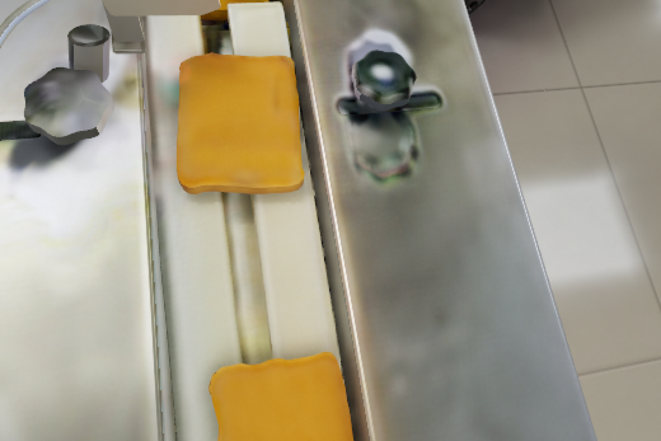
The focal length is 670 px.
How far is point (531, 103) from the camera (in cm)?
147.0
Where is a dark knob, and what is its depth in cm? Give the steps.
Position in the image: (383, 84)
Endpoints: (352, 70), (413, 89)
Apparent size = sqrt((413 - 352)^2 + (89 - 70)^2) = 64 px
Physical size ≈ 3.7 cm
Distance from the camera = focal length * physical size / apparent size = 670 * 3.7 / 64 = 38.7 cm
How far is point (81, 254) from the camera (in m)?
0.340
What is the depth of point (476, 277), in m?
0.376
